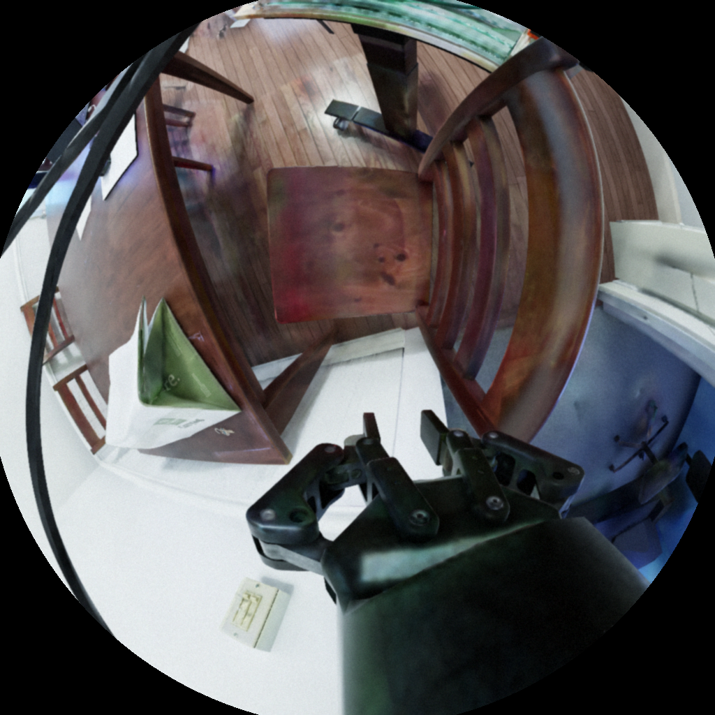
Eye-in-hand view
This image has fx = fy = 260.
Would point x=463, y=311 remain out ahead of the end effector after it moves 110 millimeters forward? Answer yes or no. yes
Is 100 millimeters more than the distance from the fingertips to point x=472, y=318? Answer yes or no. no
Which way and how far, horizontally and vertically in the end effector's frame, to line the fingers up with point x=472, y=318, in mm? 137 millimeters to the right and 67 millimeters up
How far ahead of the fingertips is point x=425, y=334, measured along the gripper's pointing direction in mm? 346 millimeters
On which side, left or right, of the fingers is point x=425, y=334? right
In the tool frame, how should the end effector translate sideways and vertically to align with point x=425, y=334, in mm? 129 millimeters to the right and 25 millimeters up
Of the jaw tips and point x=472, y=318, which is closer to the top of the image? point x=472, y=318
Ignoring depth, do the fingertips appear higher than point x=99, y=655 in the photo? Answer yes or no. yes
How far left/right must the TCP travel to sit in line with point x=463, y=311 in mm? 155 millimeters to the right
